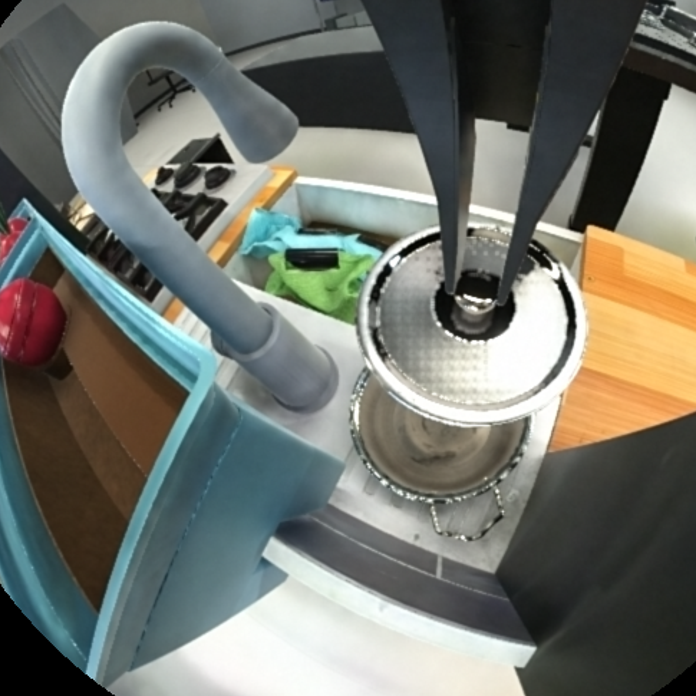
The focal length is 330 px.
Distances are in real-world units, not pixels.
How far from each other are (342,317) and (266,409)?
9.6cm

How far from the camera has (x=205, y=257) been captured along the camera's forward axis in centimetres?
11.7

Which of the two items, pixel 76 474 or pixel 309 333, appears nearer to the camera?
pixel 76 474

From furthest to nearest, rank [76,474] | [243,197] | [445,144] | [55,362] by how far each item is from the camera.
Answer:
[243,197], [55,362], [76,474], [445,144]

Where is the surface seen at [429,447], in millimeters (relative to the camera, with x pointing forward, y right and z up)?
(185, 47, -60)

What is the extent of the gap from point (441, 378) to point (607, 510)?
0.245ft

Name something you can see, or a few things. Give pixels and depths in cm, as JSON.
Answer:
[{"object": "gray faucet", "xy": [99, 167], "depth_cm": 6.7}, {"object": "red radish plant", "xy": [38, 310], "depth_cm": 12.2}]

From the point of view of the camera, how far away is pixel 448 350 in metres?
0.119

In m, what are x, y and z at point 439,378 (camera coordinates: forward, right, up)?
(0.117, 0.033, -0.012)

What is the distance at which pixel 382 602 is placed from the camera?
0.077 meters

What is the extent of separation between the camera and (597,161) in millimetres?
308

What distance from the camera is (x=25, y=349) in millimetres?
118

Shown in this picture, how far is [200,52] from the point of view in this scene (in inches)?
3.27

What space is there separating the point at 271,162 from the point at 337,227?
1.326 m

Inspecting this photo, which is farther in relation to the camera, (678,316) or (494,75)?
(678,316)

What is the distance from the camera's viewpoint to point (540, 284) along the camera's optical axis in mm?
121

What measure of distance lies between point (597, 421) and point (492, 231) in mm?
137

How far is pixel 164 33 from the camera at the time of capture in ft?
0.211
